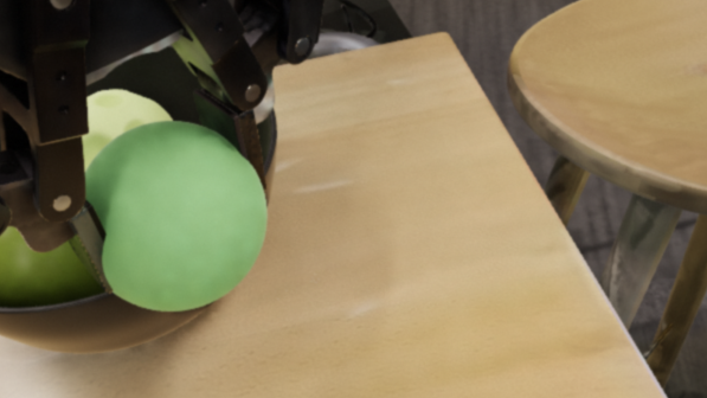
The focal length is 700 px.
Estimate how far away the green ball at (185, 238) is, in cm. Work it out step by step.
Physical size: about 5.8 cm
Endpoints: (156, 122), (202, 306)
Apparent size = sqrt((202 - 156)^2 + (306 - 122)^2) = 190 px
Distance = focal length * physical size / apparent size = 700 * 5.8 / 190 = 21.4 cm
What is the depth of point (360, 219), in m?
0.347
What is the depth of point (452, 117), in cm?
39.0
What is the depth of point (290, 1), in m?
0.196
